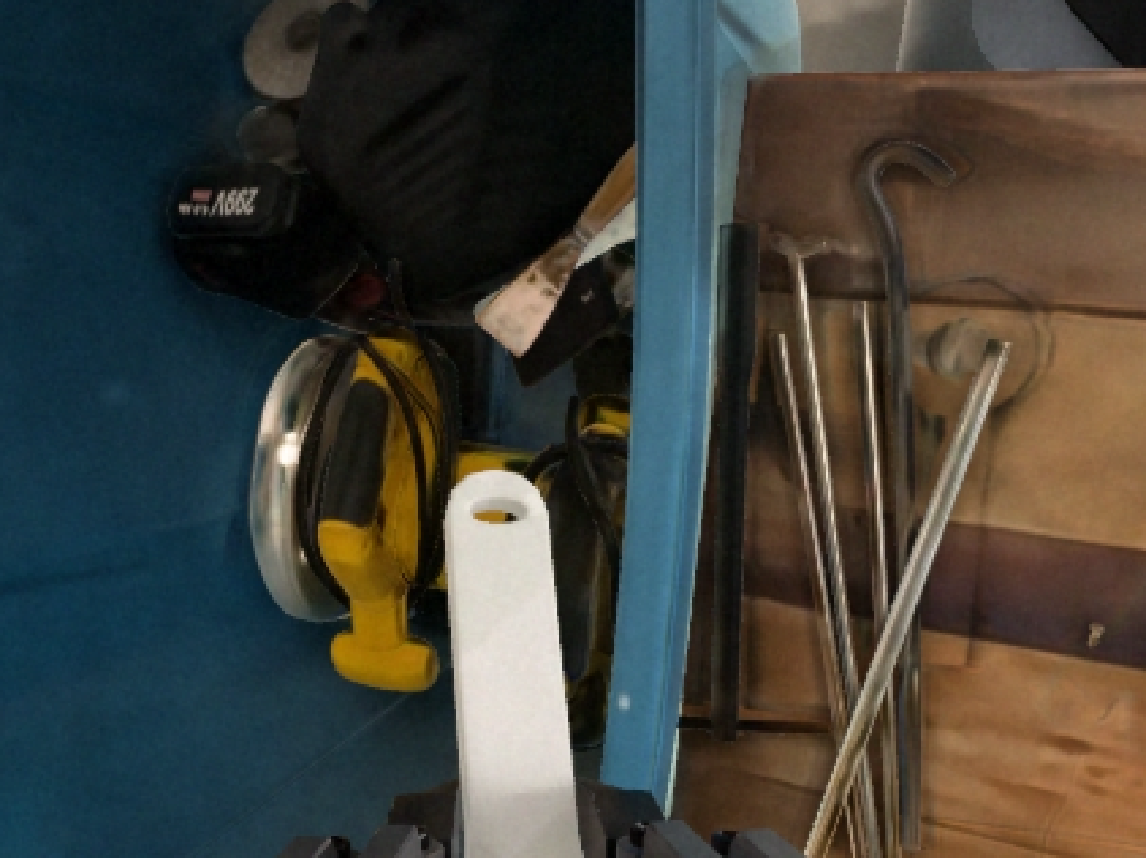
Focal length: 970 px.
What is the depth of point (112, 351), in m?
0.697
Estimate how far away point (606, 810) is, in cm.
18.0
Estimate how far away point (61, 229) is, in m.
0.650
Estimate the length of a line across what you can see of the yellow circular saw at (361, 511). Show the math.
Real span ≈ 27.0 cm
Edges: (312, 621), (447, 326)
Span in the image = √((447 − 312)² + (621 − 326)²) = 324 px
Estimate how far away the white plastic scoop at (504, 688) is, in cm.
21.8
